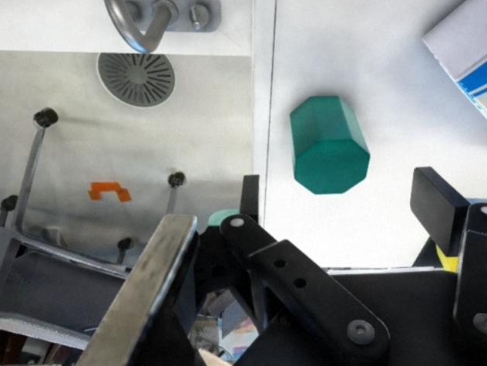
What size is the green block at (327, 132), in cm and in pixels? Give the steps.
True span ≈ 5.3 cm
Endpoints: (323, 95), (335, 193)
Span in the image = √((335 − 323)² + (193 − 95)²) = 99 px
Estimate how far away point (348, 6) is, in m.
0.17
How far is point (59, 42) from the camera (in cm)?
56.5
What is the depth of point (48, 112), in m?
1.13
